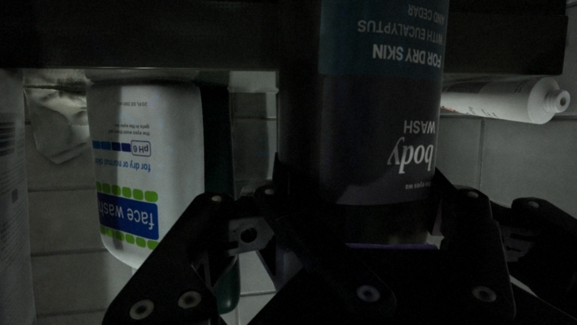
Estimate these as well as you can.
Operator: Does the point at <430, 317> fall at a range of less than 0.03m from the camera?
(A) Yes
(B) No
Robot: B
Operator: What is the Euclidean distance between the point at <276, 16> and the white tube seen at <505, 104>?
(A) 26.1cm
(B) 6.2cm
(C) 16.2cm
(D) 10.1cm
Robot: C
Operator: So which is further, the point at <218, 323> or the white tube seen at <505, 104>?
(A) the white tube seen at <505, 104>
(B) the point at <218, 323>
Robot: A
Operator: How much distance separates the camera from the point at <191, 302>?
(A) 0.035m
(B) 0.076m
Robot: B
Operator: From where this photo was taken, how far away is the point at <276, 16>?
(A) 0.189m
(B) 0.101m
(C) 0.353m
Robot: A
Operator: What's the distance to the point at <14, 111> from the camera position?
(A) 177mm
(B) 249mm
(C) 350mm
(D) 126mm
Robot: A
